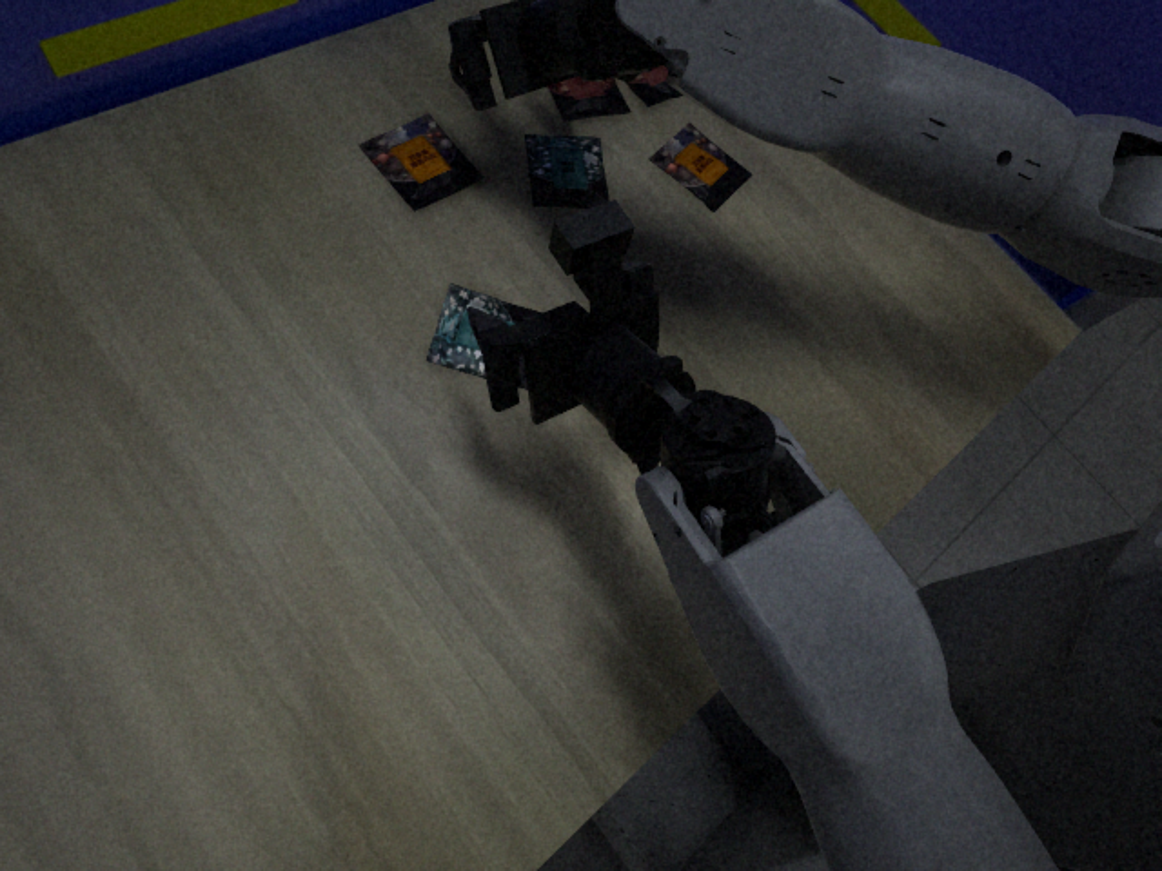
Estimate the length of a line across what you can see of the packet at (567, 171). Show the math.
True span ≈ 7.9 cm
Endpoints: (528, 171), (604, 171)
Apparent span = 604 − 528 = 76 px
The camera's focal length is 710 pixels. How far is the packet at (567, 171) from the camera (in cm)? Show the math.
Distance from the camera = focal length × true span ÷ apparent span = 710 × 7.9 ÷ 76 = 73.8 cm
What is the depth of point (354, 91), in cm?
69.7
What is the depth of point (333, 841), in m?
0.466
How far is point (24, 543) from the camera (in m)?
0.489
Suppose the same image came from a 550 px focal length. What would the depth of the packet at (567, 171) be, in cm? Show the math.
Distance from the camera = focal length × true span ÷ apparent span = 550 × 7.9 ÷ 76 = 57.2 cm
